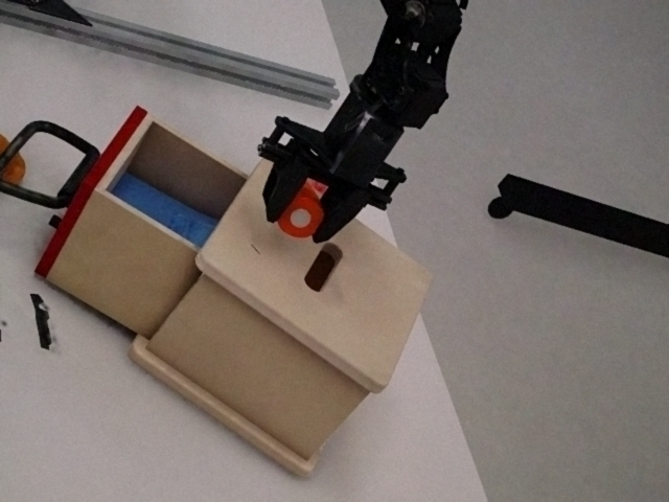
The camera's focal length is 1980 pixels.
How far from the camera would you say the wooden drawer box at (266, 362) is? Around 1.36 m
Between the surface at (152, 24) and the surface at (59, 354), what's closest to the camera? The surface at (59, 354)
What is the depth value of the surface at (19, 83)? Around 1.52 m
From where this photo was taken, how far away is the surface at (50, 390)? Around 1.32 m
